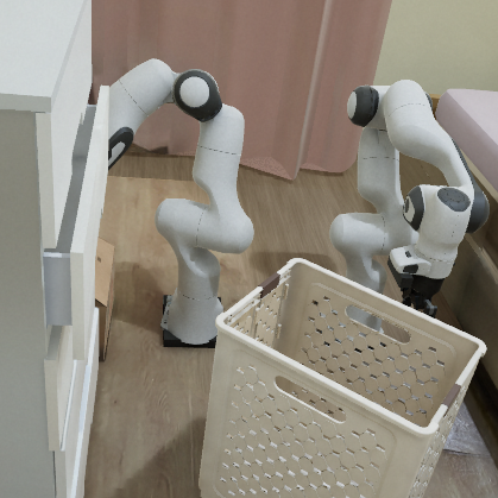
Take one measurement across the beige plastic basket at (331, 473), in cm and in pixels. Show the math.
Actual size ~ 43.6 cm
Edges: (211, 380), (430, 480)
Size in the image = sqrt((430 - 211)**2 + (480 - 380)**2) = 241 px
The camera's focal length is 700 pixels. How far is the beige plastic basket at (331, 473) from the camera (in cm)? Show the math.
Distance = focal length * actual size / size in the image = 700 * 43.6 / 241 = 126.6 cm
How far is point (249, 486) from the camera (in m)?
1.349
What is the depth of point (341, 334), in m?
1.413
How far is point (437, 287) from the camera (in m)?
1.494
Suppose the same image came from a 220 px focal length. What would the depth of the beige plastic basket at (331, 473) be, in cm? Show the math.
Distance = focal length * actual size / size in the image = 220 * 43.6 / 241 = 39.8 cm
